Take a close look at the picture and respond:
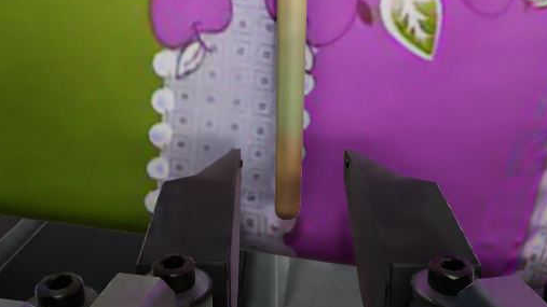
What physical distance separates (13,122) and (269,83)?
62mm

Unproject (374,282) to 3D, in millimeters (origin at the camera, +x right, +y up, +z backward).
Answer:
(15, -20, -98)

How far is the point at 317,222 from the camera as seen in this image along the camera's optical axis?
0.163 meters

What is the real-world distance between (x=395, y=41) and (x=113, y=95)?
67mm

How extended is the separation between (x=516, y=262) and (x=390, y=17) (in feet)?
0.238

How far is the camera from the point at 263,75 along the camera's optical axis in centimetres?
15.0

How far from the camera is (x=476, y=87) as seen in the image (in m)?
0.150

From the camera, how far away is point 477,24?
14.5cm

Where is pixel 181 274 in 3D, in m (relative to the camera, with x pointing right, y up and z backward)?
(-0.011, -0.014, -0.077)

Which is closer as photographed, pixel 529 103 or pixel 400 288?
pixel 400 288

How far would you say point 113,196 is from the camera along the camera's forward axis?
6.32 inches

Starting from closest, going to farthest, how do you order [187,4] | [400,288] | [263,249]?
[400,288], [187,4], [263,249]

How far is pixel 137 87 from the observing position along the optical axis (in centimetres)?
15.1

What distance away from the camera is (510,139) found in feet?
0.508

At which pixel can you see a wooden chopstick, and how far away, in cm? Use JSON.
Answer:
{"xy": [287, 193], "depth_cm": 15.2}

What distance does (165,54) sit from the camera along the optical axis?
0.486 feet

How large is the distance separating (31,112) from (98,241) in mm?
321

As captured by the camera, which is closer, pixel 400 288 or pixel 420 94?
pixel 400 288
